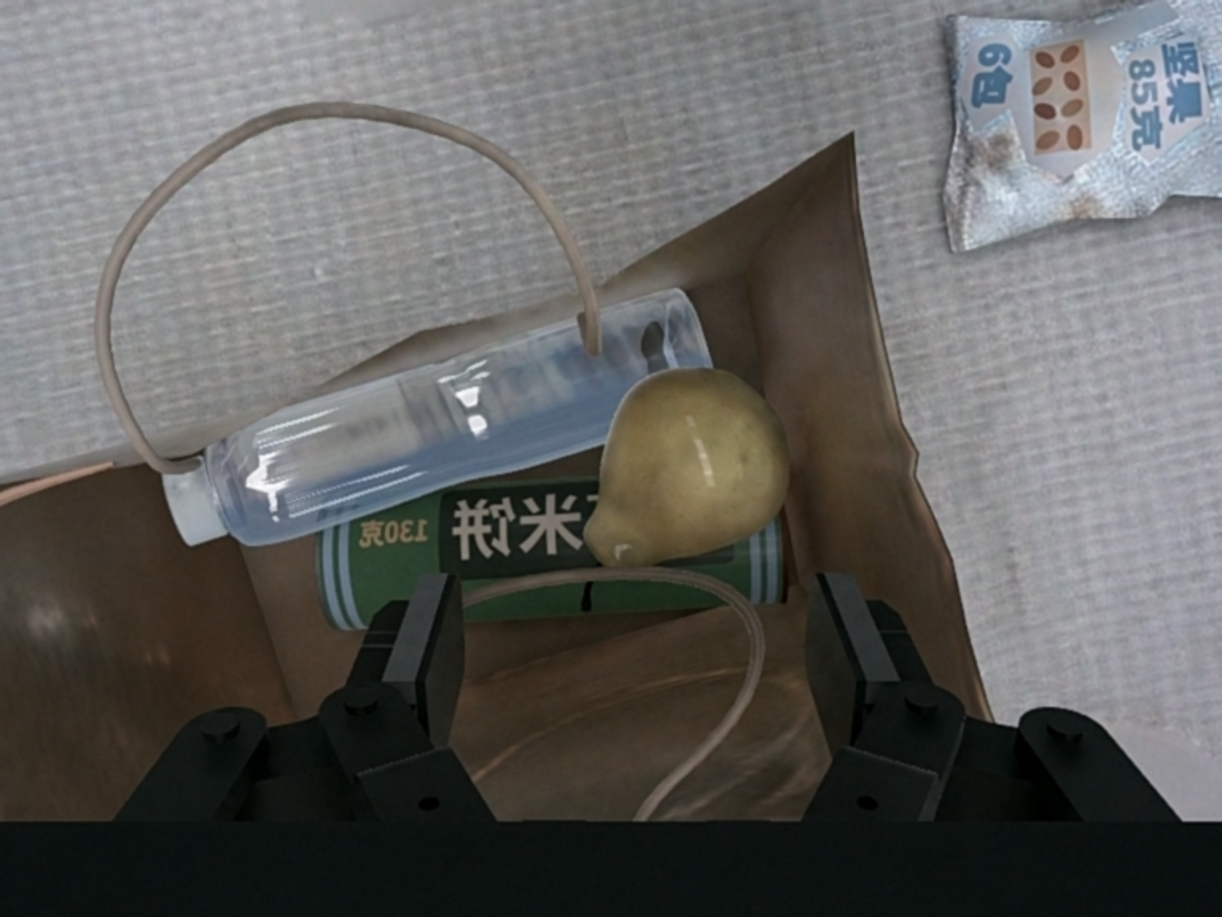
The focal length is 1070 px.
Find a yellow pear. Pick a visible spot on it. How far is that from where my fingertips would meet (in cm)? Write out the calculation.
Where the fingertips would meet: at (634, 619), depth ≈ 19.9 cm
Yellow pear: at (691, 484), depth ≈ 40.8 cm
Forward = object depth − fingertip depth = 40.8 − 19.9 = 20.9 cm
Right of the fingertips ≈ 2.6 cm
Down from the fingertips ≈ -2.0 cm
Total distance = √(forward² + right² + down²) = √(20.9² + 2.6² + (-2.0)²) = 21.2 cm
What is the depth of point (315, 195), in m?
0.53
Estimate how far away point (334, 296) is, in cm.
52.9
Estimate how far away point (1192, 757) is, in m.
0.53
